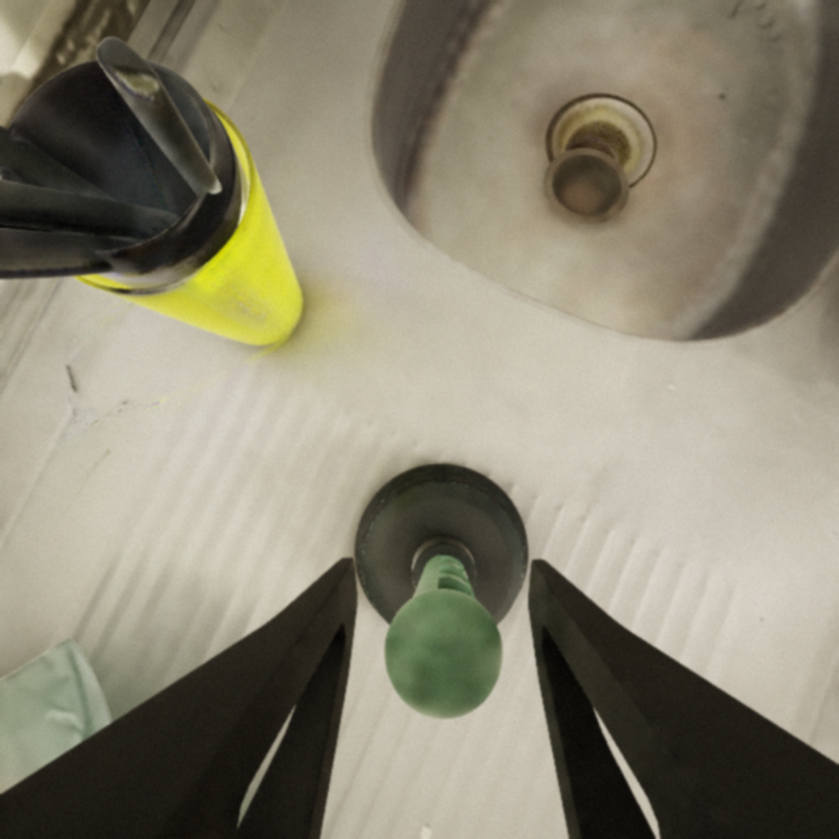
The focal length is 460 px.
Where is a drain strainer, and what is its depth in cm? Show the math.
Position in the image: (591, 180)
Edge pixels: (544, 186), (628, 186)
Size in the image = 628 - 544 = 84 px
Actual size ≈ 6.8 cm
Depth = focal length × actual size / size in the image = 460 × 6.8 / 84 = 37.2 cm
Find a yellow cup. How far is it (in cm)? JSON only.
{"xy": [231, 294], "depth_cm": 18.3}
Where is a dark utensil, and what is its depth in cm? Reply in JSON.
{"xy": [80, 215], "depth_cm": 14.2}
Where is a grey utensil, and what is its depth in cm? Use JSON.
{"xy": [133, 81], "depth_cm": 8.9}
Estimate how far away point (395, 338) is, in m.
0.270
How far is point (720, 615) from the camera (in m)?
0.249
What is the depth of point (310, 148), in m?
0.284
